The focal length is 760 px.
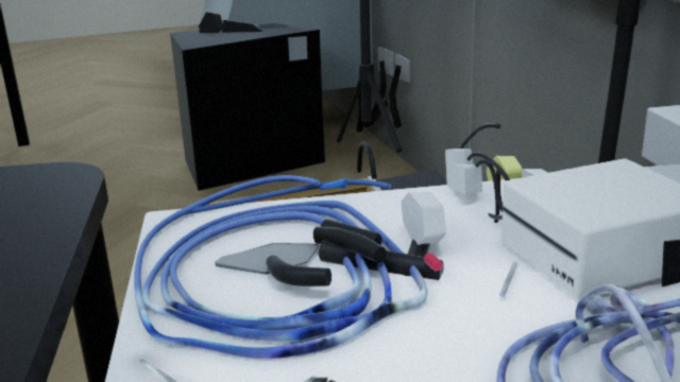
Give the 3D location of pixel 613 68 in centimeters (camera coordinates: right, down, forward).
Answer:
(47.2, -21.2, 131.7)

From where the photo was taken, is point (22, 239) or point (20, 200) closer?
point (22, 239)

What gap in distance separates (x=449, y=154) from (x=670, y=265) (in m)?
0.217

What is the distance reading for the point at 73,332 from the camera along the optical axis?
5.878ft

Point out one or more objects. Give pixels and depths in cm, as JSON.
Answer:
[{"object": "blue cable coil", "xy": [268, 330], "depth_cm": 46.6}]

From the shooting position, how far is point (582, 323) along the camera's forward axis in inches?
17.60

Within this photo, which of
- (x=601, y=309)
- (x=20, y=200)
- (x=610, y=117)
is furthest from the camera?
(x=610, y=117)

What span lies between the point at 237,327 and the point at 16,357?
12.6 cm

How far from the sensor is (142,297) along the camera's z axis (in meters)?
0.515

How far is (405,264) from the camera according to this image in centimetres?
53.5

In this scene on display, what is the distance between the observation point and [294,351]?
17.72 inches

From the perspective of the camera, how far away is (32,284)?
19.54 inches

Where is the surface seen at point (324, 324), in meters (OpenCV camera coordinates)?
(-0.009, 0.082, 0.469)

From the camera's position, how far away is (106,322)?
2.389 feet

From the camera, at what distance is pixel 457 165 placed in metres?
0.650

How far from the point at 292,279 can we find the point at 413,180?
2.336 feet

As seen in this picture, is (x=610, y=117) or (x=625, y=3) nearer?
(x=625, y=3)

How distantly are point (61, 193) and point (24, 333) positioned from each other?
217mm
